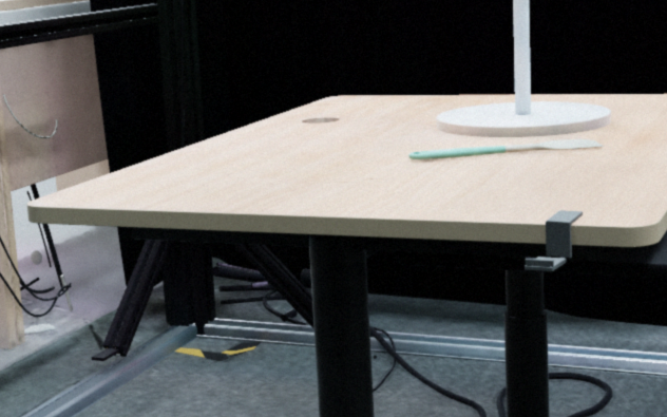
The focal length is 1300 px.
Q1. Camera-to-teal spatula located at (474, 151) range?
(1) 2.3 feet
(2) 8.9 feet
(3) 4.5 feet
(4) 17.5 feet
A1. 3

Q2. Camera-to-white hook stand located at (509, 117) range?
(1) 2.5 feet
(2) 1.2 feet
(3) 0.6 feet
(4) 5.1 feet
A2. 4

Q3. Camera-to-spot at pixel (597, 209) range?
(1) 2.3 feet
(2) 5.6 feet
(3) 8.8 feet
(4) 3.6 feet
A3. 4

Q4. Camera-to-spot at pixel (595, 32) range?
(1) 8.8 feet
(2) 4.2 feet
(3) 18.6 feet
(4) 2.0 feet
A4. 1

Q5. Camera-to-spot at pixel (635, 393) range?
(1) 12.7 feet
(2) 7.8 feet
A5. 2

